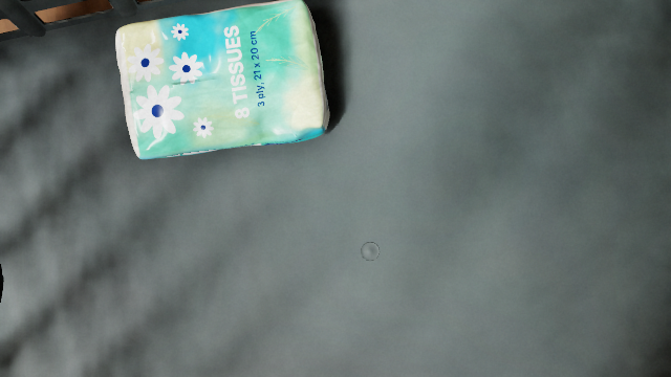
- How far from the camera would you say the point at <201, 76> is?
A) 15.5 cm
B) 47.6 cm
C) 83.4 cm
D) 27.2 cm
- D
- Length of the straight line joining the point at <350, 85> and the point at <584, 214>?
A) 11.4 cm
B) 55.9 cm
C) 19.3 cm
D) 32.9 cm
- A
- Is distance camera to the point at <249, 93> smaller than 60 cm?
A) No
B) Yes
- B
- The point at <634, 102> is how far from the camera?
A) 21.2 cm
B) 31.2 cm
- B
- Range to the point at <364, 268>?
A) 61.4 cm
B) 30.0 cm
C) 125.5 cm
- B
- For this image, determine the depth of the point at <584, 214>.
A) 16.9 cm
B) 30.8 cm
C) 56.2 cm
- B
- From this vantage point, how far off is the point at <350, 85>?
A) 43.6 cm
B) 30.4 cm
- B
